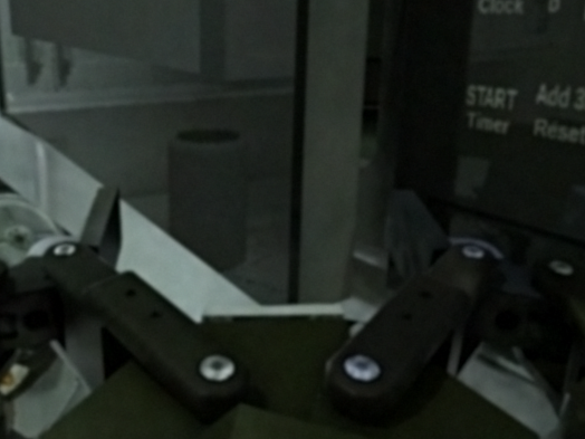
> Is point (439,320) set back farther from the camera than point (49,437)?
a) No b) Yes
b
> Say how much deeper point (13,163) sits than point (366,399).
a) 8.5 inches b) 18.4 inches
b
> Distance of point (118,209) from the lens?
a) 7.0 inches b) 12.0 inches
a
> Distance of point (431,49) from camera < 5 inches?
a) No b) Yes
a
